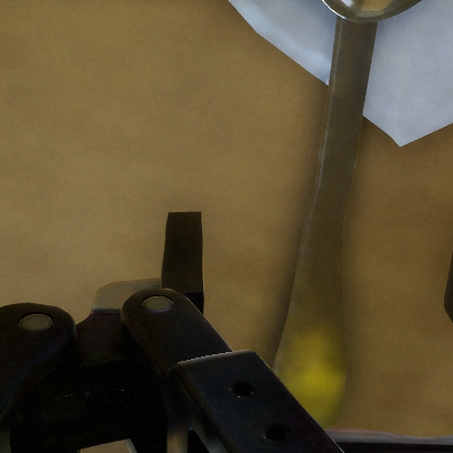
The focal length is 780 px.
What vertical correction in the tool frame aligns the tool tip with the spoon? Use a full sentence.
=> The TCP, moving up or down in the tool frame to center on the spoon, needs to go 4.3 cm down.
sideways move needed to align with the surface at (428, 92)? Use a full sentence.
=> The sideways correction needed to align the end effector with the surface at (428, 92) is 2.2 cm right.
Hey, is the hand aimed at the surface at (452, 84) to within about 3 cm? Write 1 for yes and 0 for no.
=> 0
